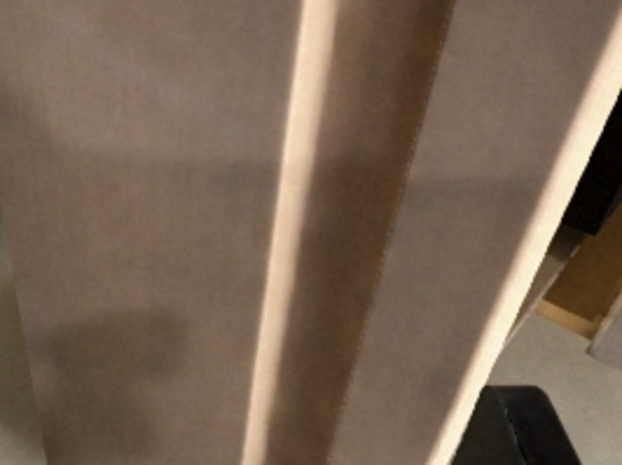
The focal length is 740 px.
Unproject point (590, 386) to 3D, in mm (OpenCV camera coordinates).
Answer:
(176, 102, 513)

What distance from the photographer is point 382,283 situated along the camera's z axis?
0.135 metres

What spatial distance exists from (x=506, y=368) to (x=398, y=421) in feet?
1.260

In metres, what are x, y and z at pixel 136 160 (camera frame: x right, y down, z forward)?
(-0.038, -0.015, 0.158)

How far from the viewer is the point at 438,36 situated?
11.9 cm

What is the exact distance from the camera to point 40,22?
0.155m

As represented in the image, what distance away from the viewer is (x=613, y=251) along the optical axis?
0.465m

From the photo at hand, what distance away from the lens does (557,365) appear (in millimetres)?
523

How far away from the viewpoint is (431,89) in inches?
4.42

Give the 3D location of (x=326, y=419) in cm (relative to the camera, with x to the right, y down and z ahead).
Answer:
(0.3, 4.6, 18.1)

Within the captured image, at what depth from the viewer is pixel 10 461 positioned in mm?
393

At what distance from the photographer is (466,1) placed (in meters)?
0.104

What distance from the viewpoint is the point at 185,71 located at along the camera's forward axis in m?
0.138
